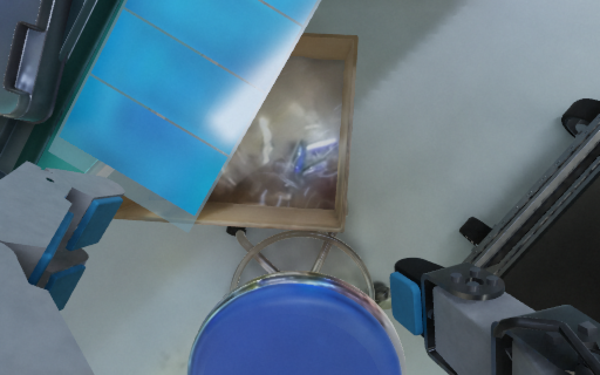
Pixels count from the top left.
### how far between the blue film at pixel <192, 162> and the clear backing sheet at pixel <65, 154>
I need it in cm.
roughly 8.0 centimetres

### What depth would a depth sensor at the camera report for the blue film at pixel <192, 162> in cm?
roughly 25.3 centimetres

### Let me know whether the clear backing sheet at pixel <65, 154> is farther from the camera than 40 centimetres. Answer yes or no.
no

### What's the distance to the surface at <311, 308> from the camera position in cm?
roughly 56.3 centimetres

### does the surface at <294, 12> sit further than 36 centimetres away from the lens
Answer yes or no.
no

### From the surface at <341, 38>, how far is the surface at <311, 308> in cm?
roughly 39.3 centimetres

